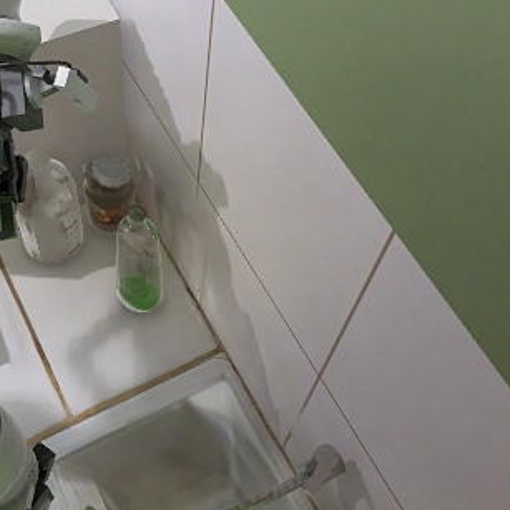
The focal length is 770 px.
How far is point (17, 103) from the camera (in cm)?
79.0
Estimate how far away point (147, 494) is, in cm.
129.4
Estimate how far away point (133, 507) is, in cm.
129.8
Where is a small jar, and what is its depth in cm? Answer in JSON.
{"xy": [112, 215], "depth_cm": 123.4}
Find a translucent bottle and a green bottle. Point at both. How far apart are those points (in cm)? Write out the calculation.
Translucent bottle: at (55, 211), depth ≈ 113.4 cm
Green bottle: at (148, 286), depth ≈ 115.3 cm
Gap across the image ≈ 17.5 cm
Depth gap = 115.3 - 113.4 = 1.9 cm
Straight-line distance = sqrt(gap across the image^2 + depth gap^2) = sqrt(17.5^2 + 1.9^2) = 17.6 cm
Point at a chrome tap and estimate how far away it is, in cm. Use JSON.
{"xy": [324, 454], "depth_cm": 85.4}
